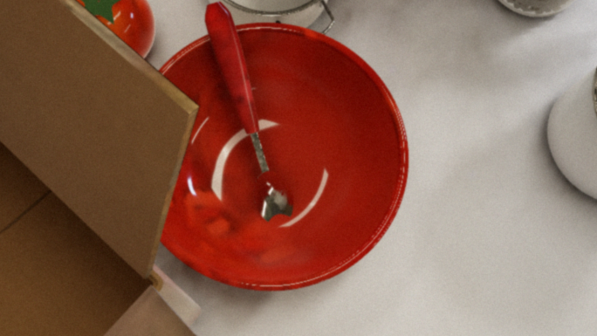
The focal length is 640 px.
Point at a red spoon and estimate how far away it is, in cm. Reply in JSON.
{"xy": [277, 202], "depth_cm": 40.7}
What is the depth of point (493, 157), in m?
0.432
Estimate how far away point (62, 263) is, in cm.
39.3
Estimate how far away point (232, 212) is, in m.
0.406
